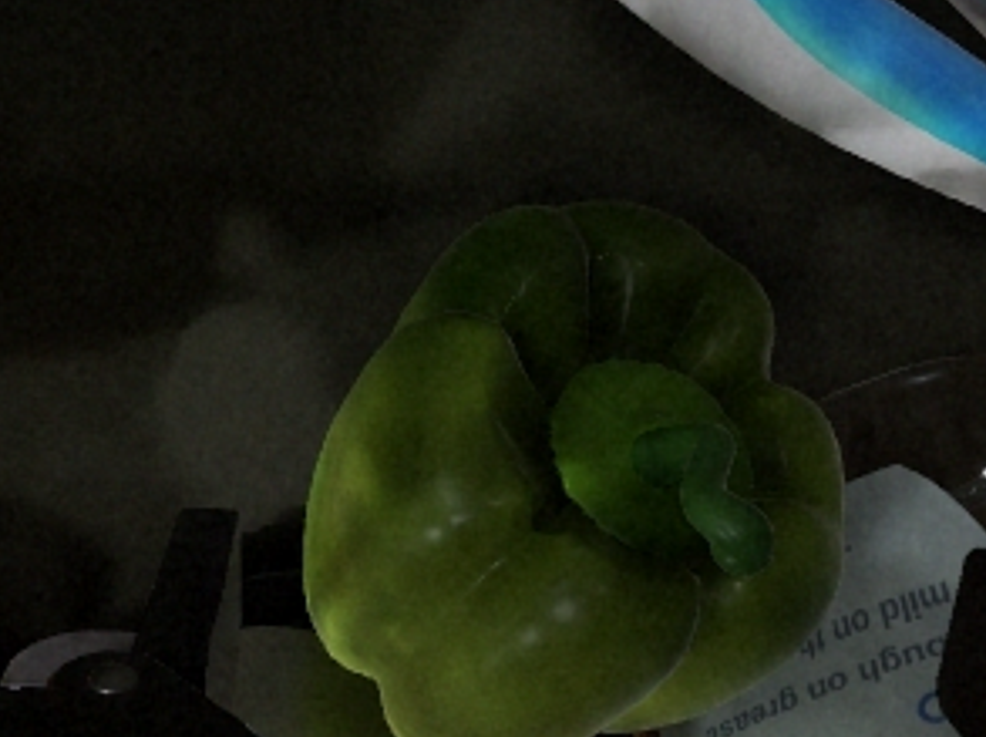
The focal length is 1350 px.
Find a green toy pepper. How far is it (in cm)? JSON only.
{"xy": [523, 398], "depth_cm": 18.4}
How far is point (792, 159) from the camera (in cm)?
20.6
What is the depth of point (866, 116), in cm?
17.4
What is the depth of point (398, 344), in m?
0.183
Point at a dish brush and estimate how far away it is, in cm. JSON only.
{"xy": [896, 92], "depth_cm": 17.1}
